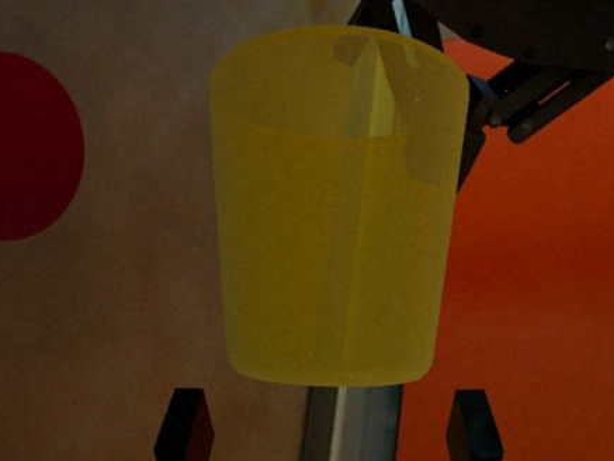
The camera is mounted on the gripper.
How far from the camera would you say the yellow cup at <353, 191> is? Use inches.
Around 4 in.
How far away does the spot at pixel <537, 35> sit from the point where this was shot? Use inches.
Maybe 5 in.
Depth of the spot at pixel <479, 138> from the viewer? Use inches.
6 in or so.
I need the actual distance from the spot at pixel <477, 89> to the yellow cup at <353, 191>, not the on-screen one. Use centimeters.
About 6 cm, straight-line.
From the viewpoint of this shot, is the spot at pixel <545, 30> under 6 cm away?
no
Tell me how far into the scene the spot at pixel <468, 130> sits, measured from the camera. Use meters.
The depth is 0.14 m.
